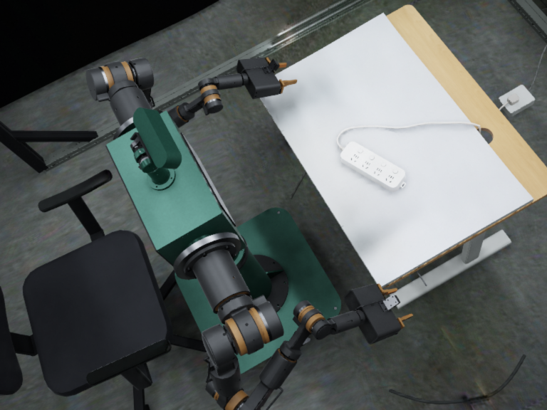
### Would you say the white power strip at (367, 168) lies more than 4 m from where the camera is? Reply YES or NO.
NO.

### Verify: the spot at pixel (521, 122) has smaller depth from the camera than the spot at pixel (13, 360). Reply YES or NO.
NO.

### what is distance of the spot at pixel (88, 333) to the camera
2.2 m.

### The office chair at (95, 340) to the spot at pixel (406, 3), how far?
2.0 m.

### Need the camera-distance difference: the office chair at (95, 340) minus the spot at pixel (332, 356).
-0.3 m.

